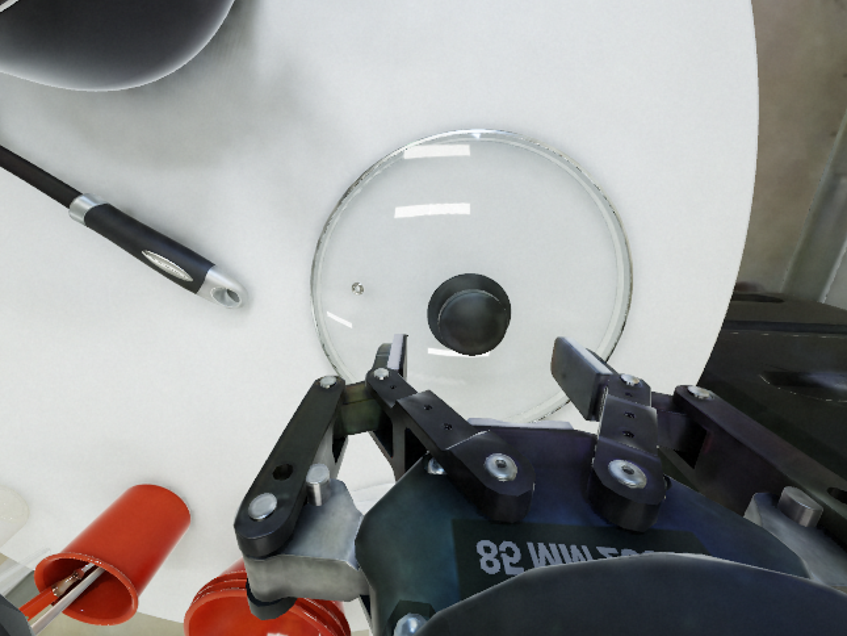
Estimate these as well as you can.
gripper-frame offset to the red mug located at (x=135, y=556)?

282 millimeters to the left, 234 millimeters down, 31 millimeters forward

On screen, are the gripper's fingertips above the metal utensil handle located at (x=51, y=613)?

yes

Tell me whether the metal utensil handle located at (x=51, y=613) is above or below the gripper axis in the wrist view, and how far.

277 millimeters down

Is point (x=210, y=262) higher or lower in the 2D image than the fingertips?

higher

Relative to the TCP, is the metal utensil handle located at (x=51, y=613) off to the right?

no

